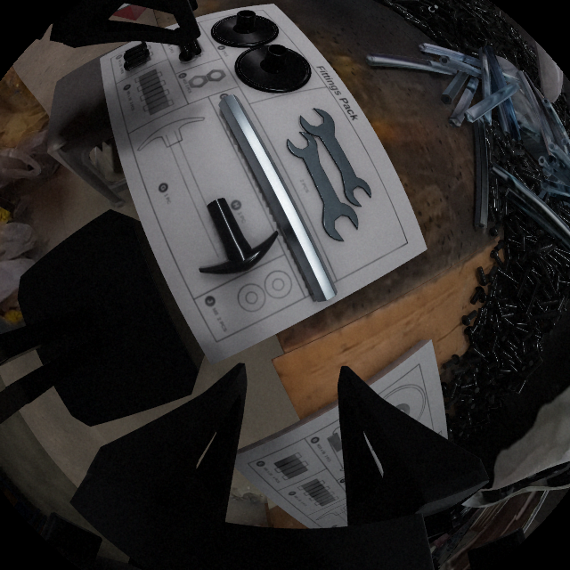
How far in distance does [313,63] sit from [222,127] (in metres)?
0.129

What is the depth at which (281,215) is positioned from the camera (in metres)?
0.170

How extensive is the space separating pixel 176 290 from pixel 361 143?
20.7cm

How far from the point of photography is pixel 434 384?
213mm

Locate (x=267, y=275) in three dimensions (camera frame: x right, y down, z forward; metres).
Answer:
(-0.013, -0.007, 0.185)

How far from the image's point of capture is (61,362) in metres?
0.376

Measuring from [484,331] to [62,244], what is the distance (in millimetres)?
1018

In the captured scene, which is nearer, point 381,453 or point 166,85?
point 381,453

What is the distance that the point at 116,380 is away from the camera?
58.9cm

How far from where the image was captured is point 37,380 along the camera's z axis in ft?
0.915

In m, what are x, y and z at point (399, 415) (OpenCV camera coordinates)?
(0.033, 0.038, 0.058)

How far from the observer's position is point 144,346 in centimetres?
60.3

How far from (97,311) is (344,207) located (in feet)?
2.397

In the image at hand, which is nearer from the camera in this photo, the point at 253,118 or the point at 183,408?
the point at 183,408

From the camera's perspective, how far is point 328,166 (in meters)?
0.187

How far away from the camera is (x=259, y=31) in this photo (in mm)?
158
